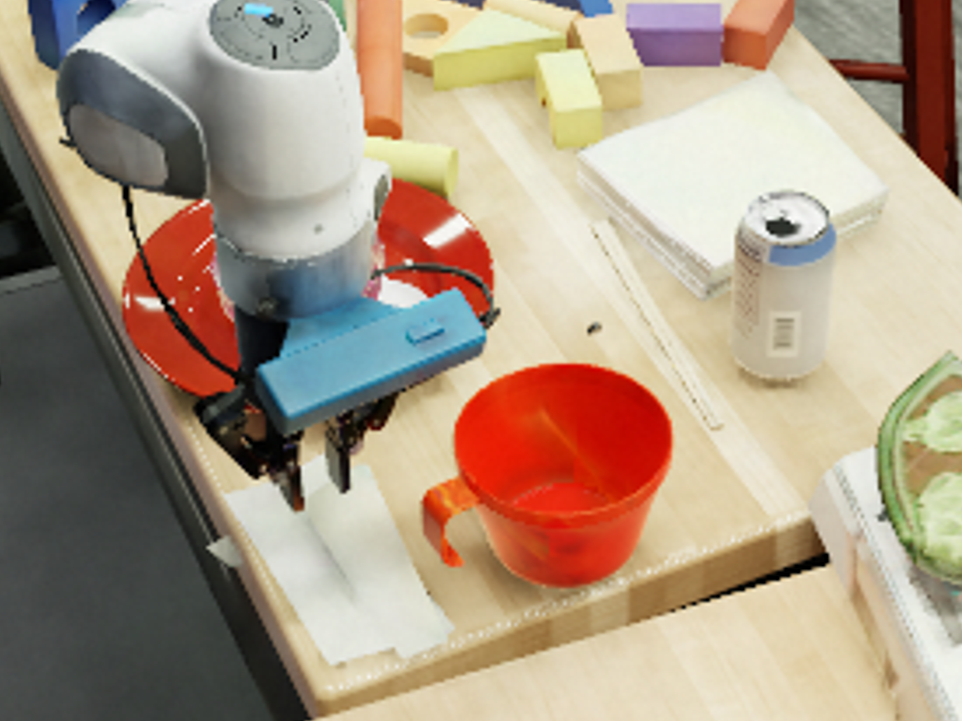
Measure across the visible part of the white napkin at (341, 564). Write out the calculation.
True size ~ 7.7 cm
Edges: (287, 593), (398, 534)
Apparent size = sqrt((398 - 287)**2 + (593 - 534)**2) = 126 px
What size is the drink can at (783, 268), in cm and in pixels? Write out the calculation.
True size ~ 12.6 cm
Edges: (776, 377), (789, 189)
Apparent size = sqrt((789 - 776)**2 + (377 - 189)**2) = 188 px
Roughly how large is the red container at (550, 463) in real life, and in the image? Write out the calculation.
True size ~ 13.9 cm
Edges: (509, 569), (596, 364)
Apparent size = sqrt((596 - 509)**2 + (569 - 364)**2) = 223 px
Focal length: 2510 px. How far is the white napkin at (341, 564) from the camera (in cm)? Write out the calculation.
Distance from the camera = focal length * true size / apparent size = 2510 * 7.7 / 126 = 153.4 cm
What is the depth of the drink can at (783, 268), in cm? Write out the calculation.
Distance from the camera = focal length * true size / apparent size = 2510 * 12.6 / 188 = 168.2 cm
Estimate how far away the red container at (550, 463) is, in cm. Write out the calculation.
Distance from the camera = focal length * true size / apparent size = 2510 * 13.9 / 223 = 156.5 cm
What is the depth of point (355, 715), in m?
1.465
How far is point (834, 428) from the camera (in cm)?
164.8
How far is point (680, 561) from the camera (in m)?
1.558
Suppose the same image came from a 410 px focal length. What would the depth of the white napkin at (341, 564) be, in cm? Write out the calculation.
Distance from the camera = focal length * true size / apparent size = 410 * 7.7 / 126 = 25.1 cm
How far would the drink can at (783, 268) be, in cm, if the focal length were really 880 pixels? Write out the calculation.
Distance from the camera = focal length * true size / apparent size = 880 * 12.6 / 188 = 59.0 cm
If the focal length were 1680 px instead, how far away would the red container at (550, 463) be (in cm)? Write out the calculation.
Distance from the camera = focal length * true size / apparent size = 1680 * 13.9 / 223 = 104.7 cm
